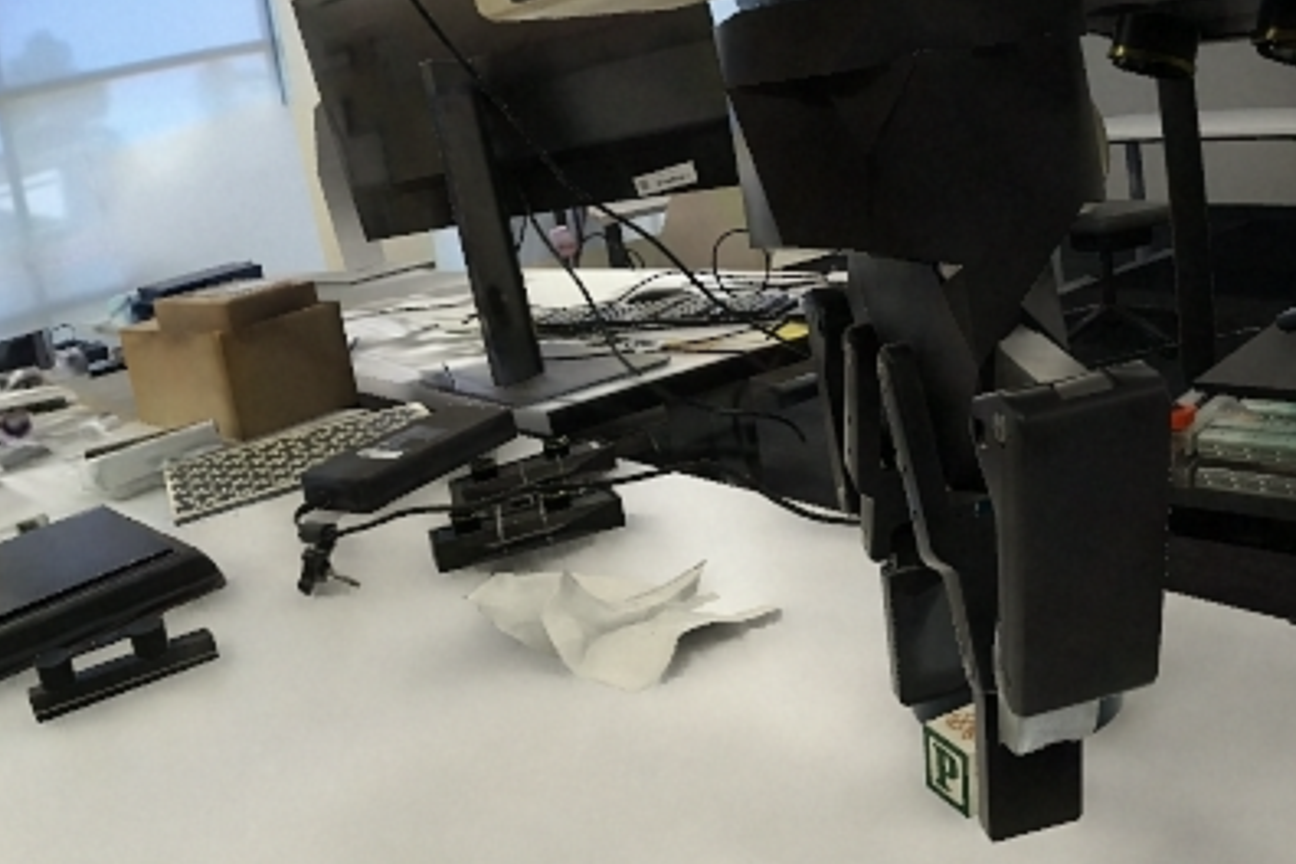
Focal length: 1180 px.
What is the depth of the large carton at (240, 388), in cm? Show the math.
True size ≈ 13.1 cm
Edges: (235, 330), (246, 441)
Size in pixels = √((246 − 235)² + (441 − 330)²) = 112 px
Depth = focal length × true size ÷ size in pixels = 1180 × 13.1 ÷ 112 = 138.0 cm
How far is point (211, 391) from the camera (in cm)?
135.4
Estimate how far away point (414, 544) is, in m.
0.85
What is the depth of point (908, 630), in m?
0.28
